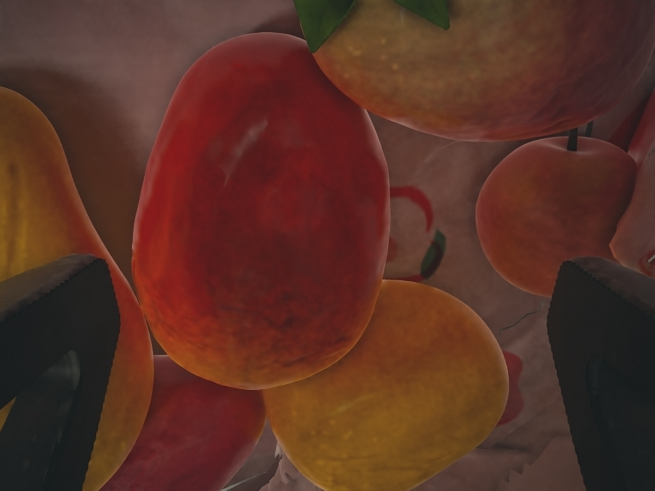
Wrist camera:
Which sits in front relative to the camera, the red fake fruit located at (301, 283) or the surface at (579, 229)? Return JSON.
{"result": "red fake fruit located at (301, 283)"}

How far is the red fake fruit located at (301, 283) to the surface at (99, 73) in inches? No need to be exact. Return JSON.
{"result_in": 2}

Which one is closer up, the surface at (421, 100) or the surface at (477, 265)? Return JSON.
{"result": "surface at (421, 100)"}

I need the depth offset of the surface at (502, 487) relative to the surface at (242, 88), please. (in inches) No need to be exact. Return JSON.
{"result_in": 5}

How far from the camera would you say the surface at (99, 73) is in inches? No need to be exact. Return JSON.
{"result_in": 5}

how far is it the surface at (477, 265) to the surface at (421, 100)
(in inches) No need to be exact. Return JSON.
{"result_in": 4}

